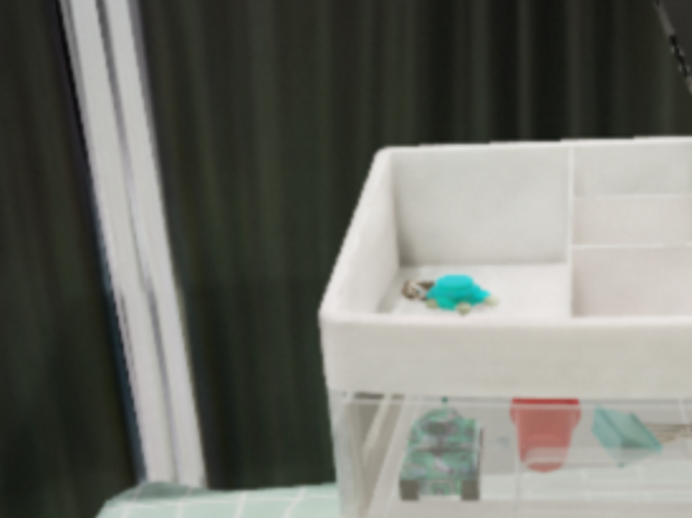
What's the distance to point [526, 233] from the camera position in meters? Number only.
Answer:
0.505
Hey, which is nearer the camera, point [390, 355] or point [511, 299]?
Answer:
point [390, 355]
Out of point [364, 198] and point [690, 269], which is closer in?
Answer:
point [690, 269]
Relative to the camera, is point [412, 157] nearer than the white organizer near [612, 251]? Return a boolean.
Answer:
false
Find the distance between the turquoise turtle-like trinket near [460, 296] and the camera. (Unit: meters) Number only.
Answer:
0.449
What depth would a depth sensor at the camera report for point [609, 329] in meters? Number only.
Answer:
0.357
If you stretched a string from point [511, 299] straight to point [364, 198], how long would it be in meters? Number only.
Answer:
0.079
